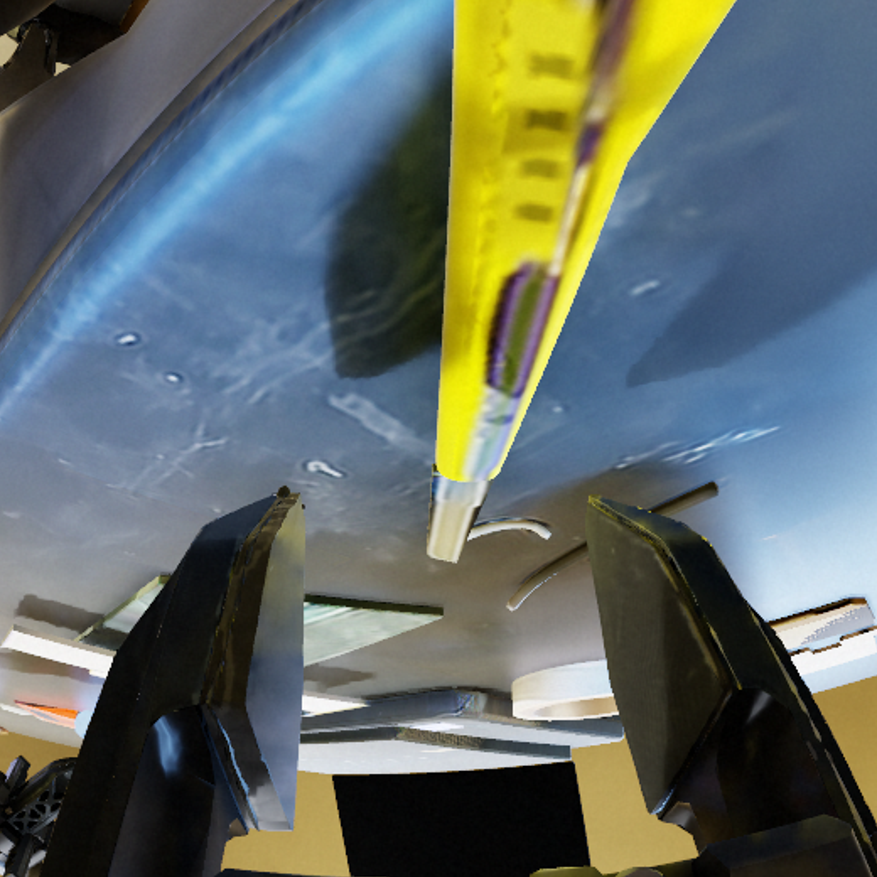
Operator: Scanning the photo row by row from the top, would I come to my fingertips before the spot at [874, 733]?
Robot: Yes.
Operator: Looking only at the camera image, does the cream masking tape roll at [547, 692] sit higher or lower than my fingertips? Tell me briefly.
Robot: In the camera image, the cream masking tape roll at [547, 692] appears lower than the fingertips.
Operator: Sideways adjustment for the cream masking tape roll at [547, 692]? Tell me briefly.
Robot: From here, 0.074 m right.
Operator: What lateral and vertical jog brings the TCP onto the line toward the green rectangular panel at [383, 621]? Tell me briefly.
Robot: Move 0.012 m left and 0.106 m down to align with the green rectangular panel at [383, 621].
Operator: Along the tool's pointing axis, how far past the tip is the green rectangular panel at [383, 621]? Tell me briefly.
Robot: I'd say 0.078 m.
